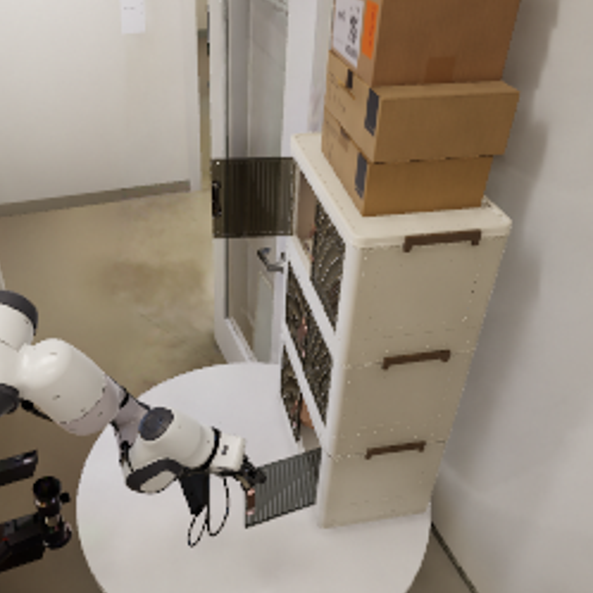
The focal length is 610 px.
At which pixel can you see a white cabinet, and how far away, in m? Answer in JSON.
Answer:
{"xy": [386, 408], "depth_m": 1.300}

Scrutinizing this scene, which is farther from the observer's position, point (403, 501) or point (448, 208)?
point (403, 501)

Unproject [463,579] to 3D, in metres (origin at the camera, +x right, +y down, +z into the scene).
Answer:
(0.425, 0.728, 1.609)

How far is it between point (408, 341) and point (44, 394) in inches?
26.34

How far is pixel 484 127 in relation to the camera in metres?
1.052

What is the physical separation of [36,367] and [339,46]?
78.5 cm

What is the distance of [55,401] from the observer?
912 millimetres

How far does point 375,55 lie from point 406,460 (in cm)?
88.1

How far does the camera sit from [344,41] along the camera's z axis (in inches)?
44.44

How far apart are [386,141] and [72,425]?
2.252 feet

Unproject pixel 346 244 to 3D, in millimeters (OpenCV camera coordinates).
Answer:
(85, -92, 1080)

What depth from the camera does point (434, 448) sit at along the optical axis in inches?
55.93

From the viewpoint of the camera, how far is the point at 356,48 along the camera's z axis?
107.3 cm

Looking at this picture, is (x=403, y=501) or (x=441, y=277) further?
(x=403, y=501)

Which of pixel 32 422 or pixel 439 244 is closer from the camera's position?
pixel 439 244

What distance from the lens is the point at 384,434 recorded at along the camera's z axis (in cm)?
135.0

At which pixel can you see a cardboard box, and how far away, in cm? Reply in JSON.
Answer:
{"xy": [475, 5], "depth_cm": 99.0}

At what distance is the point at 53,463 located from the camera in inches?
97.17

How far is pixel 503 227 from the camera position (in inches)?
42.93
